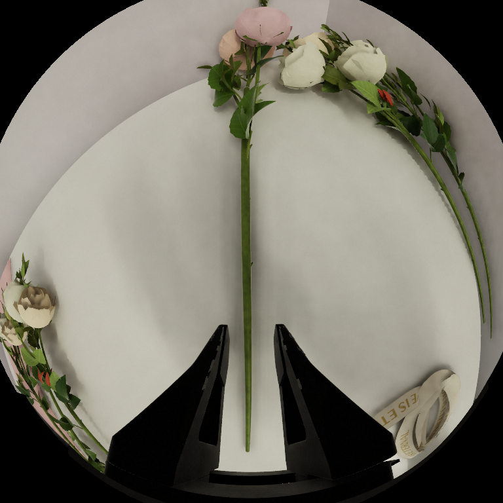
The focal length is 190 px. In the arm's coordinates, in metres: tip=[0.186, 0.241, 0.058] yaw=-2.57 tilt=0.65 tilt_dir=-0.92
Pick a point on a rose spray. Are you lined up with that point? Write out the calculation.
Rose spray: at (246, 41)
Going straight down, the gripper lands at: (254, 318)
Offset right in the picture ≈ -0.003 m
Offset up in the picture ≈ 0.263 m
Picture right, in the arm's axes = (cos(yaw), sin(yaw)) = (cos(-2.57), sin(-2.57)) = (-0.841, -0.541)
Picture up, in the arm's axes = (-sin(yaw), cos(yaw)) = (0.541, -0.841)
Move = offset right * picture right + offset up * picture up = -0.003 * (-0.841, -0.541) + 0.263 * (0.541, -0.841) = (0.145, -0.220) m
Goal = tip + move = (0.186, 0.241) + (0.145, -0.220) = (0.331, 0.021) m
Length of the move = sqrt(0.145^2 + (-0.220)^2) = 0.263 m
Lined up (within 0.02 m)? 0.263 >= 0.02, so no
